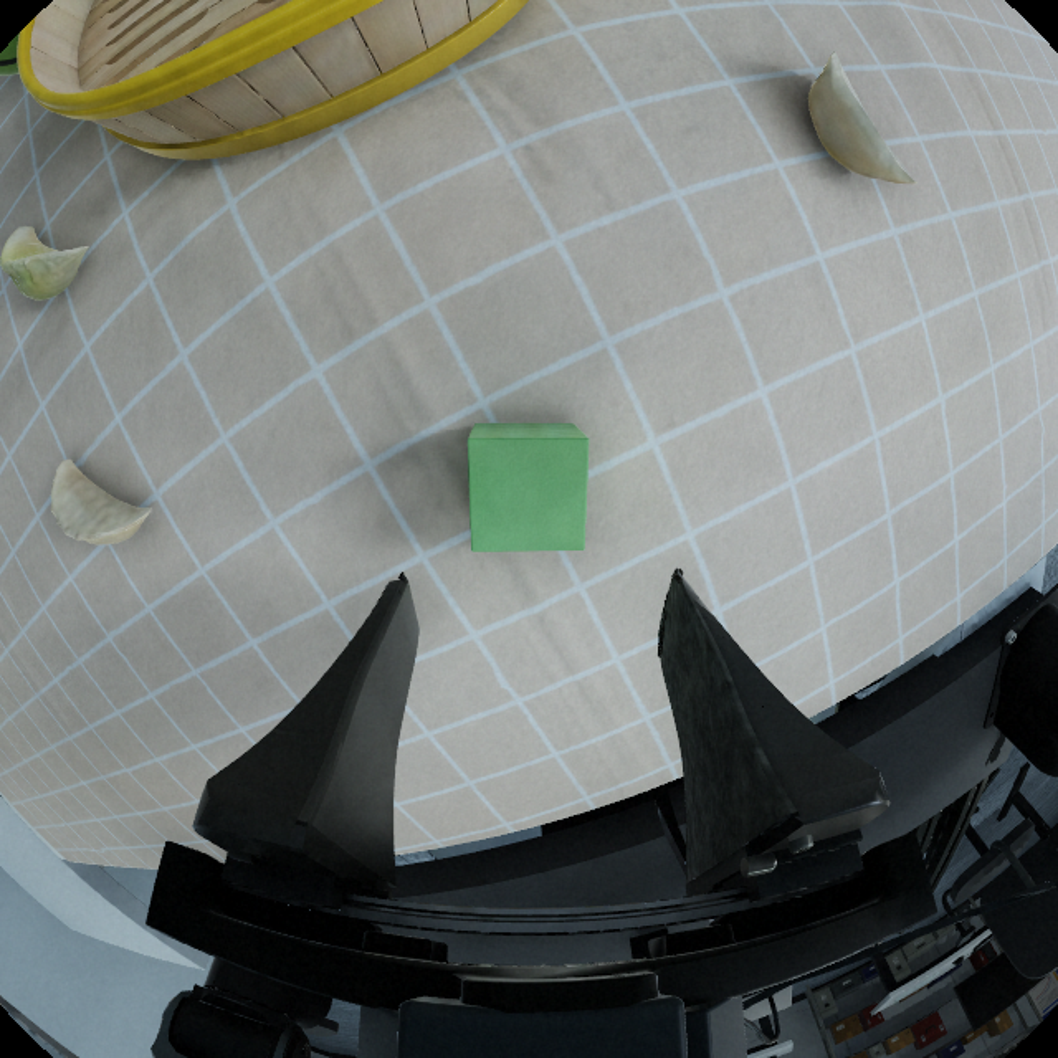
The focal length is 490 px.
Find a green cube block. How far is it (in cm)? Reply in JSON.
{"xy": [513, 463], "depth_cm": 13.7}
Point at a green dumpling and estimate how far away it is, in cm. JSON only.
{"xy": [43, 273], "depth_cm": 11.3}
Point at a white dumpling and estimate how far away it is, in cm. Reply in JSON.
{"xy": [848, 114], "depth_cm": 10.7}
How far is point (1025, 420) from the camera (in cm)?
16.7
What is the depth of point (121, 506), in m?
0.163
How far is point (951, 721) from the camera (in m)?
0.214
